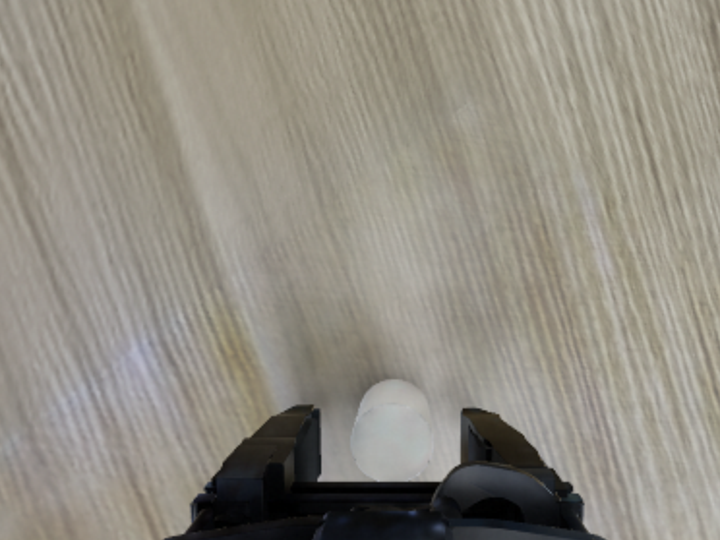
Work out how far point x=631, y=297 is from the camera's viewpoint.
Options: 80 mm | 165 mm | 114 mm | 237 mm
165 mm
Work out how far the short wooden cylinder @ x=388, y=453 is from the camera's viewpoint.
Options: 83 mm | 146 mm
146 mm
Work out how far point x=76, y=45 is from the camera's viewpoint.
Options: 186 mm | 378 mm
186 mm
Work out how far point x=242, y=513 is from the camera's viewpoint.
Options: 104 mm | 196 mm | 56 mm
104 mm
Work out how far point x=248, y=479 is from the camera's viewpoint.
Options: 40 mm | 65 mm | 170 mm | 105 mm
105 mm
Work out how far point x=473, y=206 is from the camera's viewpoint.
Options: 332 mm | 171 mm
171 mm
